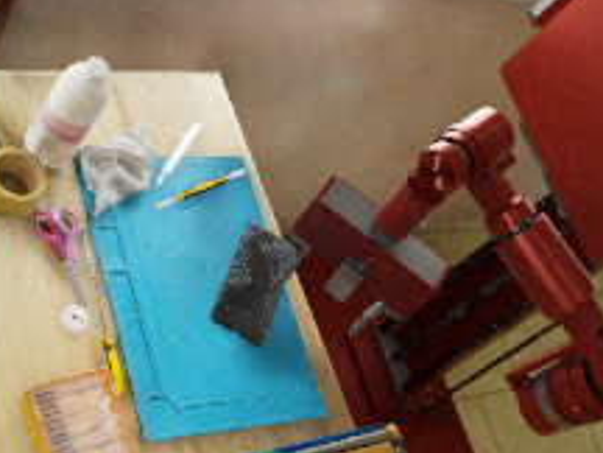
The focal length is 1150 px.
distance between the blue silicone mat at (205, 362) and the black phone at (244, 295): 0.11 m
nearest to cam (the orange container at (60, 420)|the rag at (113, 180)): The orange container
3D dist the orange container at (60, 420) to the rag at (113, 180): 0.32 m
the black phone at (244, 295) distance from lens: 1.38 m
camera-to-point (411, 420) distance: 2.20 m
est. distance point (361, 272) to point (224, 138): 0.34 m
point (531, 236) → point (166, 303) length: 0.44 m
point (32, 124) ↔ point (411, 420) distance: 1.11 m
